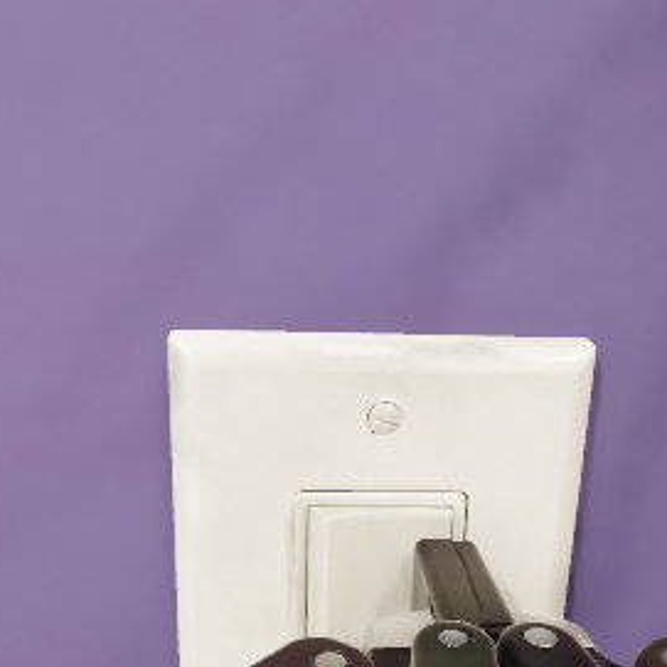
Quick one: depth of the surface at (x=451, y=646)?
116 mm
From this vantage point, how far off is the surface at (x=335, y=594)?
161 mm
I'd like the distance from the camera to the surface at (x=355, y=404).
161 mm
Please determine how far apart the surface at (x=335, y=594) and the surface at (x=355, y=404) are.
36 mm
